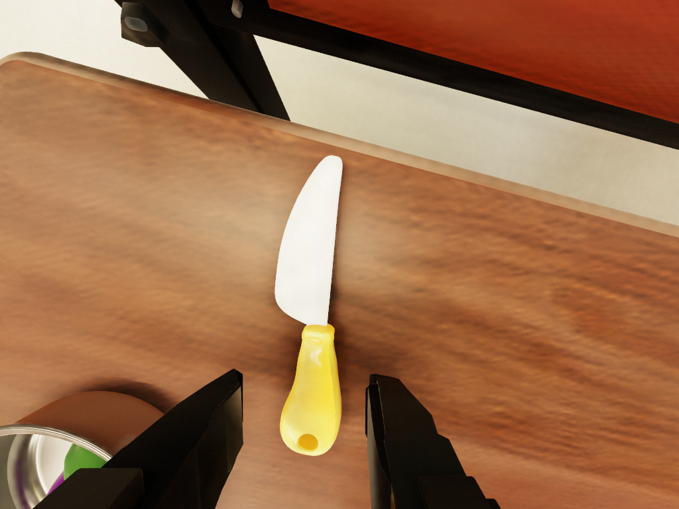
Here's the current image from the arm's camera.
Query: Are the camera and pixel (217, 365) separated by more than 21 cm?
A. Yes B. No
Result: B.
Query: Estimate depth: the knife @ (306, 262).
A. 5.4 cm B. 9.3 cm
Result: B.
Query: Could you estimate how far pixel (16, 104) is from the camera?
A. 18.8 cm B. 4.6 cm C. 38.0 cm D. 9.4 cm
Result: D.
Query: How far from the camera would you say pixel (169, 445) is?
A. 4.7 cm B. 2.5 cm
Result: A.
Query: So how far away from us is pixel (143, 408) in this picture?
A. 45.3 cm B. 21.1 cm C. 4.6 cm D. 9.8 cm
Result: D.
